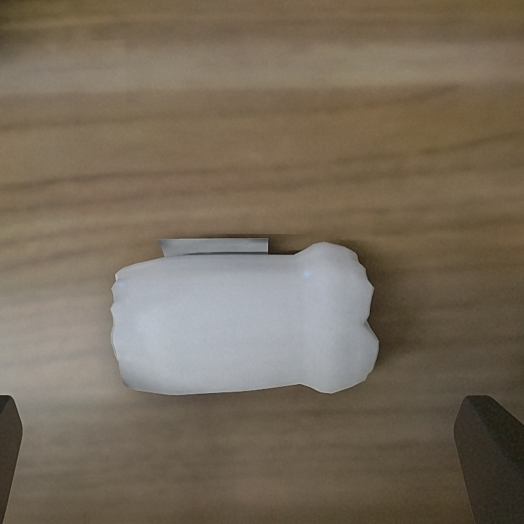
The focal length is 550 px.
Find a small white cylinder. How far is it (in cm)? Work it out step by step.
Pixel: (310, 331)
Edges: (113, 317), (369, 315)
Size in pixels = √((369 - 113)² + (317 - 315)²) = 256 px
True size ≈ 5.4 cm
Distance = focal length × true size / size in pixels = 550 × 5.4 / 256 = 11.6 cm
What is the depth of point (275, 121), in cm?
14.7
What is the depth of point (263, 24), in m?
0.148
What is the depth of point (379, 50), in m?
0.148
